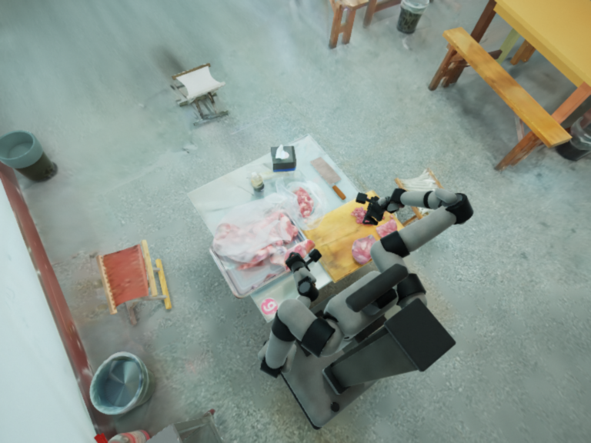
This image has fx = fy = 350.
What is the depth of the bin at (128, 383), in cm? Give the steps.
Actual size ≈ 24.9 cm
Edge pixels: (101, 364), (137, 406)
Size in pixels = sqrt((137 - 101)^2 + (406 - 364)^2) = 55 px
Depth = focal length * actual size / size in pixels = 350 * 24.9 / 55 = 158.5 cm
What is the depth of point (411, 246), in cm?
106.8
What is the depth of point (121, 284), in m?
1.748
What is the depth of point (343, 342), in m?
1.071
